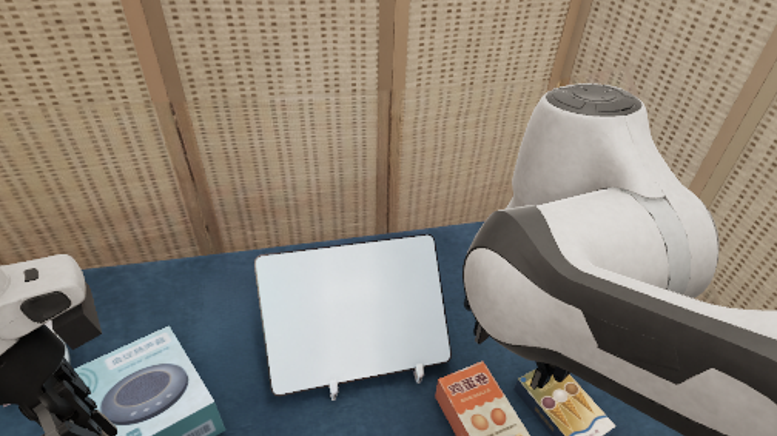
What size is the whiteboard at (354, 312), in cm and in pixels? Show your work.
Actual span ~ 29.8 cm
Endpoints: (262, 326), (443, 300)
Span in the image = sqrt((443 - 262)**2 + (326 - 300)**2) = 183 px
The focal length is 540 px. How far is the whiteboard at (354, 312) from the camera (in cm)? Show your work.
Distance = focal length * actual span / span in the image = 540 * 29.8 / 183 = 87.9 cm
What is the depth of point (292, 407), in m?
0.862
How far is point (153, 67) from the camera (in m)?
1.119
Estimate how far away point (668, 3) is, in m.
1.191
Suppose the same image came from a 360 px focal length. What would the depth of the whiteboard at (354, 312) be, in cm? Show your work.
Distance = focal length * actual span / span in the image = 360 * 29.8 / 183 = 58.6 cm
